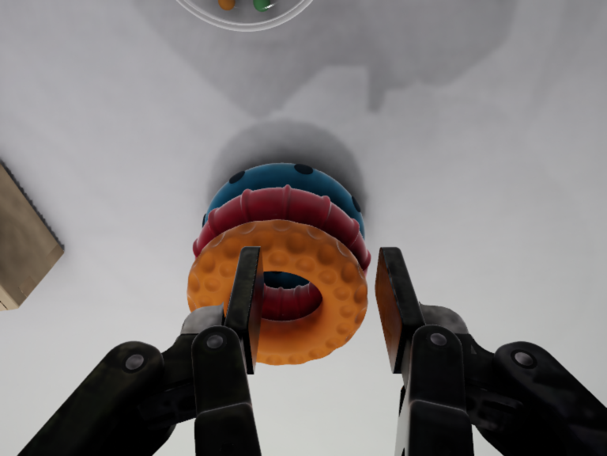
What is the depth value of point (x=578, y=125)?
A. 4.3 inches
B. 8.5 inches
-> B
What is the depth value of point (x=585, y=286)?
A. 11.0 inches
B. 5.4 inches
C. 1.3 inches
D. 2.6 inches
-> A
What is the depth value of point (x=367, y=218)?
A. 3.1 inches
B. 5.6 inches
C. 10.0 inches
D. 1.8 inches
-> C
